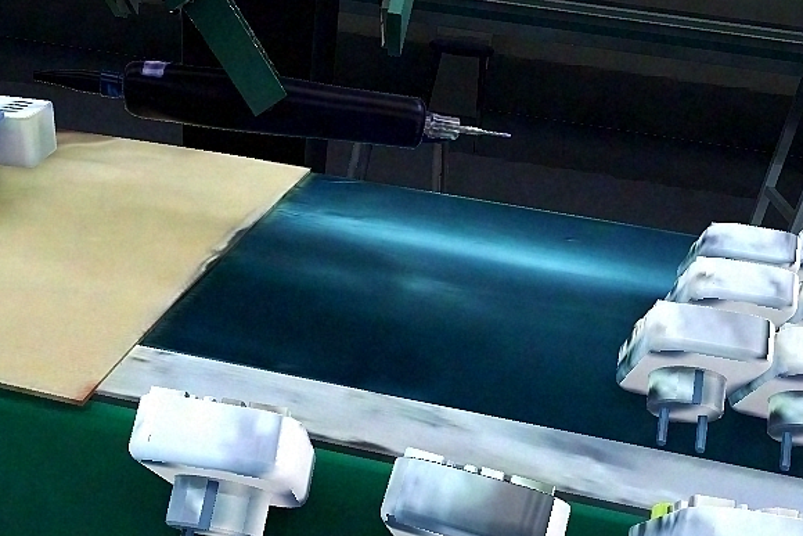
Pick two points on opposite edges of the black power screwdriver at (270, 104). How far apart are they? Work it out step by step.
True size ≈ 32.0 cm
Edge pixels: (33, 75), (510, 134)
Size in pixels = √((510 − 33)² + (134 − 75)²) = 481 px
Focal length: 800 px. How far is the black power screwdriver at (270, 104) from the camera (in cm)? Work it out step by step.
Depth = focal length × true size / size in pixels = 800 × 32.0 / 481 = 53.2 cm
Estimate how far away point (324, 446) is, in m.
0.37
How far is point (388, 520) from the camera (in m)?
0.25
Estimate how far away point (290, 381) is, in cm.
41.2
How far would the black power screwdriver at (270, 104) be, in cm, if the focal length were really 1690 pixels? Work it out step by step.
Depth = focal length × true size / size in pixels = 1690 × 32.0 / 481 = 112.4 cm
